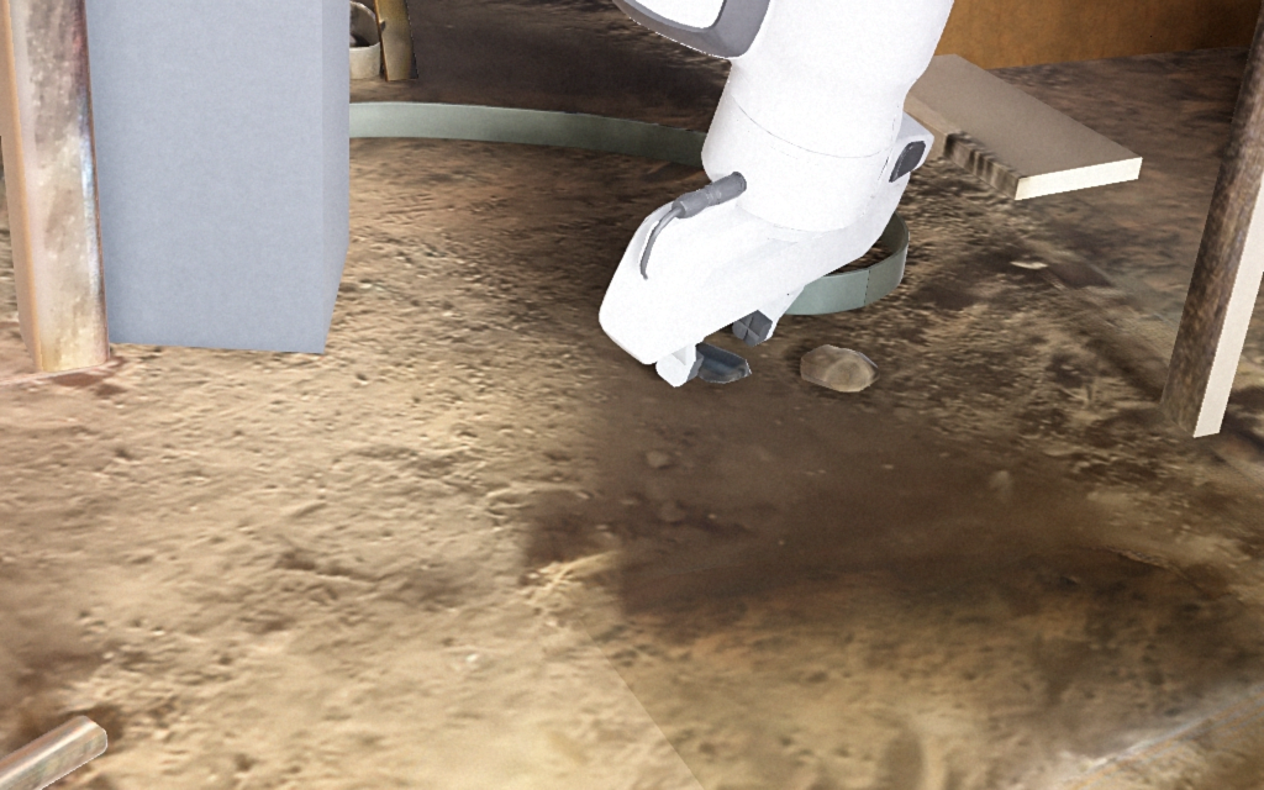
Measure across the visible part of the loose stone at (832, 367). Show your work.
Real size ≈ 4.6 cm
Edges: (801, 360), (879, 378)
Size in pixels = sqrt((879 - 801)^2 + (378 - 360)^2) = 80 px
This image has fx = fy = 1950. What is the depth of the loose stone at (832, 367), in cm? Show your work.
Distance from the camera = focal length * real size / size in pixels = 1950 * 4.6 / 80 = 112.1 cm
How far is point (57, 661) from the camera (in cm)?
81.0
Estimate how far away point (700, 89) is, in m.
1.427
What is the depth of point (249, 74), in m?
0.966
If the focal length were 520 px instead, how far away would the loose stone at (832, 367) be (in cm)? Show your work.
Distance from the camera = focal length * real size / size in pixels = 520 * 4.6 / 80 = 29.9 cm
